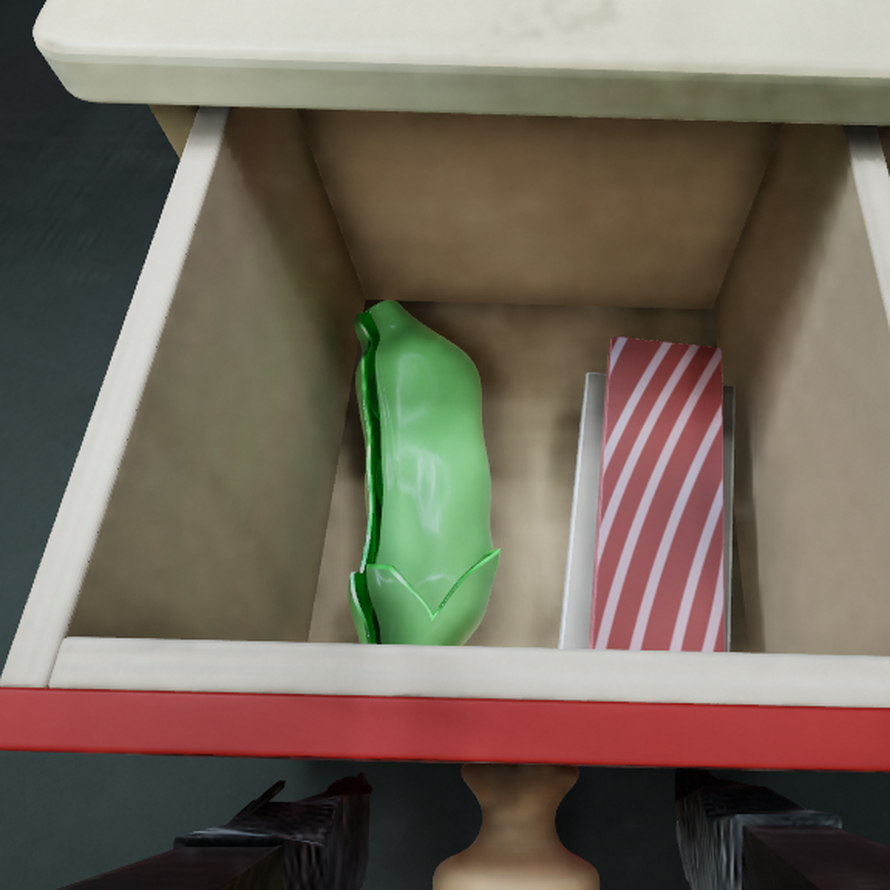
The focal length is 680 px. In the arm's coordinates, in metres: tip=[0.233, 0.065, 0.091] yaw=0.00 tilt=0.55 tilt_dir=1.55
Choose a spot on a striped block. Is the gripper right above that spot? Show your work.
Striped block: at (679, 428)
Where the gripper would land: (522, 793)
Error right in the picture ≈ 0.032 m
Error up in the picture ≈ 0.069 m
Picture right, in the arm's axes = (cos(yaw), sin(yaw)) = (cos(0.00), sin(0.00)) = (1.000, 0.000)
Picture up, in the arm's axes = (-sin(yaw), cos(yaw)) = (0.000, 1.000)
Move = error right × picture right + error up × picture up = 0.032 × (1.000, 0.000) + 0.069 × (0.000, 1.000) = (0.032, 0.069) m
Target = tip + move = (0.233, 0.065) + (0.032, 0.069) = (0.265, 0.134) m
Length of the move = √(0.032² + 0.069²) = 0.076 m
Lined up (within 0.02 m)? 0.076 ≥ 0.02, so no
